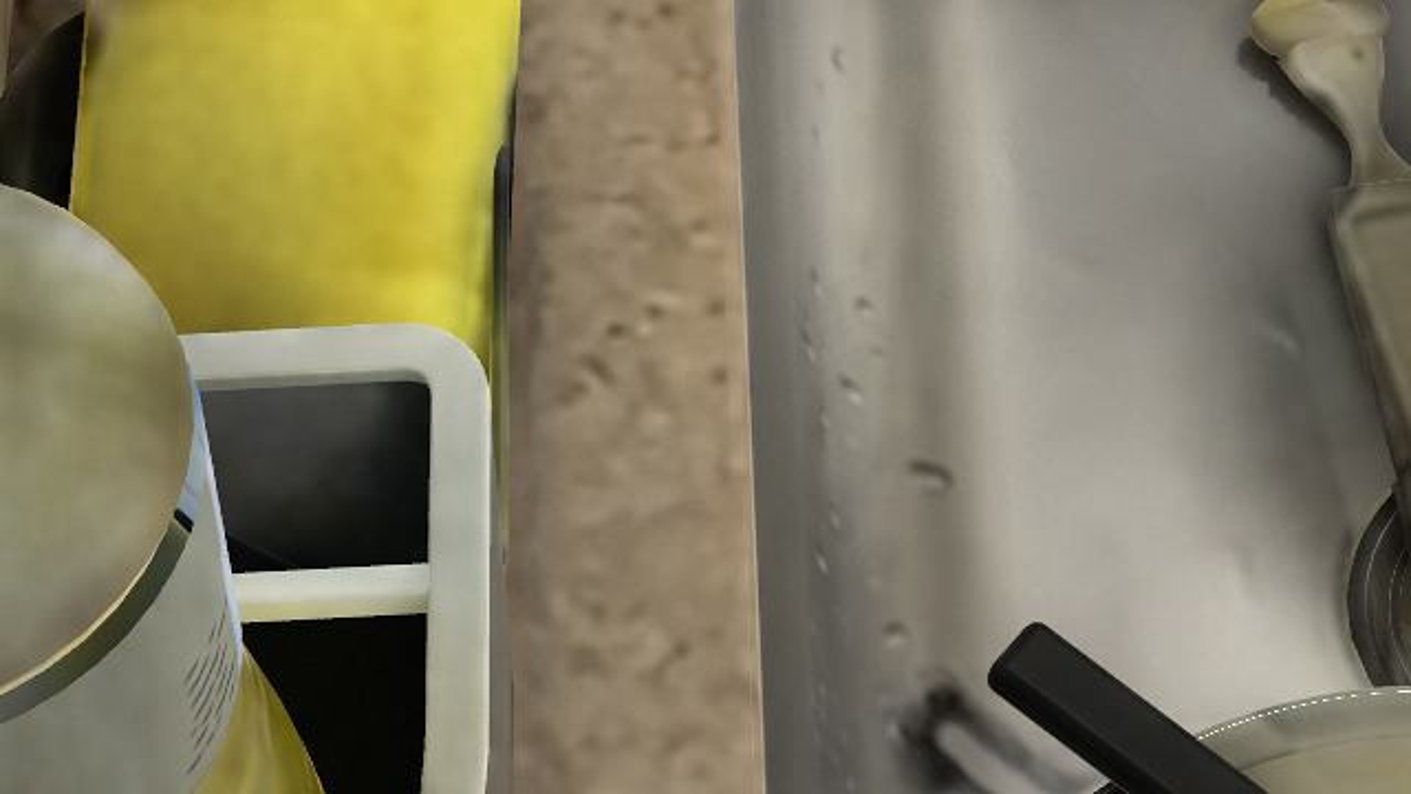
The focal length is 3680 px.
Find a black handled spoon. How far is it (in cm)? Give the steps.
Position in the image: (1145, 742)
Endpoints: (1098, 771), (1149, 703)
Size in the image = √((1149 − 1098)² + (771 − 703)²) = 85 px
Actual size ≈ 1.6 cm
Depth = focal length × actual size ÷ size in the image = 3680 × 1.6 ÷ 85 = 69.3 cm
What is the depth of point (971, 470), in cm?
75.0
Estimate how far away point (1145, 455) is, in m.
0.76
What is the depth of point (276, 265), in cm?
58.3
